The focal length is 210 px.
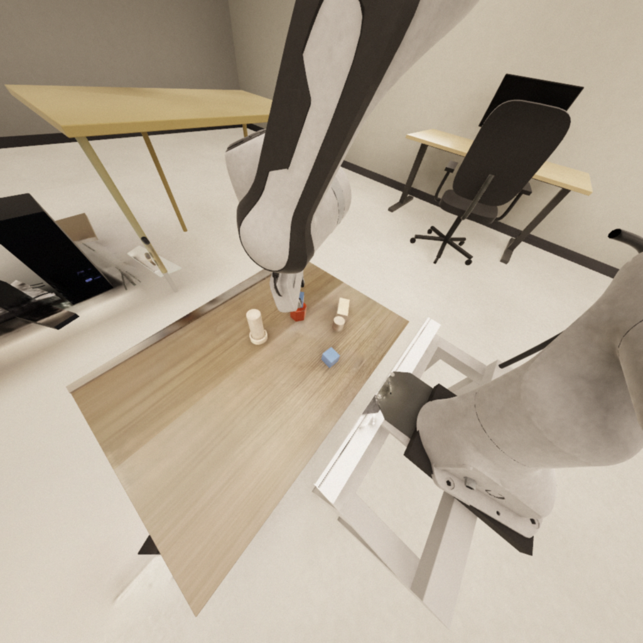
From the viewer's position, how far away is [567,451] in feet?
0.68

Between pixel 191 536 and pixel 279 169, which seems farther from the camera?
pixel 191 536

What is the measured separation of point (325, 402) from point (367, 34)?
450mm

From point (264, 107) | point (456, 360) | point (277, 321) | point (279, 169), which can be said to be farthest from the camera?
point (264, 107)

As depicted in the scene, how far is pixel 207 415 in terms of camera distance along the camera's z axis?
388 millimetres

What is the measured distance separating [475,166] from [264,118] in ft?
4.93

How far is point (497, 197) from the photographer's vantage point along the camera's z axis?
1595 millimetres

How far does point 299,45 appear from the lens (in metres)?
0.12

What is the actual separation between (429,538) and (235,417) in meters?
0.40

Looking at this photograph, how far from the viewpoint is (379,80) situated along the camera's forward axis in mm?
127

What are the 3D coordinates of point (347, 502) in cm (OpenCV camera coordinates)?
(4.7, 32.7, 37.5)

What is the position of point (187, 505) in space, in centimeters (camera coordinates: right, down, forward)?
(-20.1, 27.6, 31.3)

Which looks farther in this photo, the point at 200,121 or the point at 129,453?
the point at 200,121

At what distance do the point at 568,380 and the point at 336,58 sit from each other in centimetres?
34.0

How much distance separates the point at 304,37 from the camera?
121 mm

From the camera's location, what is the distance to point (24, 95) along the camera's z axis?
3.003 feet

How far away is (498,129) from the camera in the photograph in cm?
134.3

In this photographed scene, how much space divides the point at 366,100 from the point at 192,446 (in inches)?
19.24

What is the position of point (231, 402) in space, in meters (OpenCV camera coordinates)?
(-0.176, 0.158, 0.407)

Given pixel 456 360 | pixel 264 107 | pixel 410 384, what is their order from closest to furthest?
pixel 410 384, pixel 456 360, pixel 264 107

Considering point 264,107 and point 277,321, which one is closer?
point 277,321

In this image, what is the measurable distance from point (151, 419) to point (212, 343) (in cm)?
17.2

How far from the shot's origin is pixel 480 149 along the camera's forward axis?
57.12 inches
